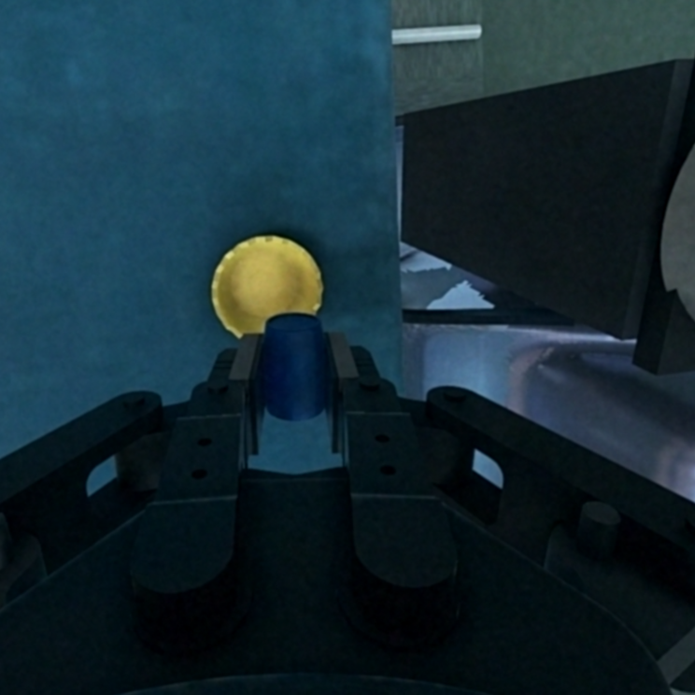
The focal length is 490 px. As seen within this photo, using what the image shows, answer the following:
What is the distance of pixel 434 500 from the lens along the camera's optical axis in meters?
0.069

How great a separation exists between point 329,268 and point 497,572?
6.82 inches

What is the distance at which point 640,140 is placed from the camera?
10.28 inches

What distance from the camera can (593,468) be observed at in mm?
90

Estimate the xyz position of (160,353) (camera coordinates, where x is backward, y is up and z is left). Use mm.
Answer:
(-218, -3, 87)

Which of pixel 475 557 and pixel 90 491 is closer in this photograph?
pixel 475 557

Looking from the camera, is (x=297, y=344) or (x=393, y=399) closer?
(x=393, y=399)

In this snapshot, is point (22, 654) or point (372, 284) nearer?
point (22, 654)

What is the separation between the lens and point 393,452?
0.083 meters

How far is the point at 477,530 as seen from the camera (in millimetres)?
76

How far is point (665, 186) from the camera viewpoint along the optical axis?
10.28 inches

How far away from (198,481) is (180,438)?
0.013 meters

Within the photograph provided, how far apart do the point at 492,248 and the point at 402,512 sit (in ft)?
1.201

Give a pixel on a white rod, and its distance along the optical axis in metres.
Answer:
(415,34), 0.849 metres

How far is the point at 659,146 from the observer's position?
0.252 meters

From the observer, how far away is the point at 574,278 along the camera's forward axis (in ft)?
1.048

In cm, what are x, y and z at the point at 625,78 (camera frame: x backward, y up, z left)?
(-26.4, 14.0, -14.2)

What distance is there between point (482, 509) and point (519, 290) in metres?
0.293
